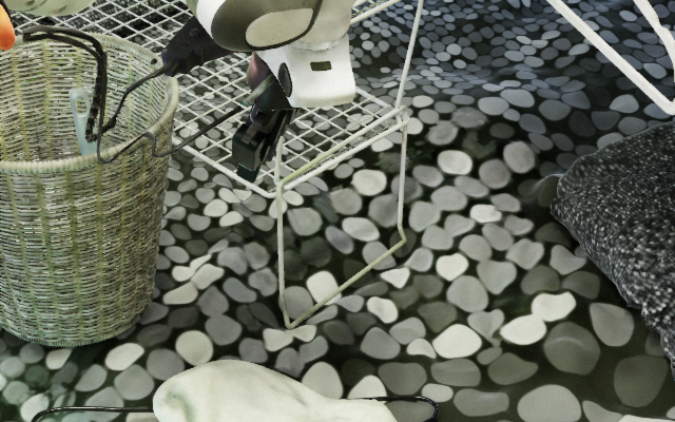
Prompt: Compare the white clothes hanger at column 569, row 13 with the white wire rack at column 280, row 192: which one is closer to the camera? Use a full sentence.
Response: Of the white wire rack at column 280, row 192 and the white clothes hanger at column 569, row 13, the one nearer the lens is the white clothes hanger.

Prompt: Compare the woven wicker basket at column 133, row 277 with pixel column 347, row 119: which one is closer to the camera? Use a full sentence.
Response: Of pixel column 347, row 119 and the woven wicker basket at column 133, row 277, the one nearer the lens is the woven wicker basket at column 133, row 277.

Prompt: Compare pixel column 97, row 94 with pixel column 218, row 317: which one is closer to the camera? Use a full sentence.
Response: Of pixel column 218, row 317 and pixel column 97, row 94, the one nearer the lens is pixel column 97, row 94.

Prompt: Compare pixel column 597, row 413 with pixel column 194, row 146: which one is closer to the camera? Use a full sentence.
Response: Of pixel column 194, row 146 and pixel column 597, row 413, the one nearer the lens is pixel column 597, row 413.

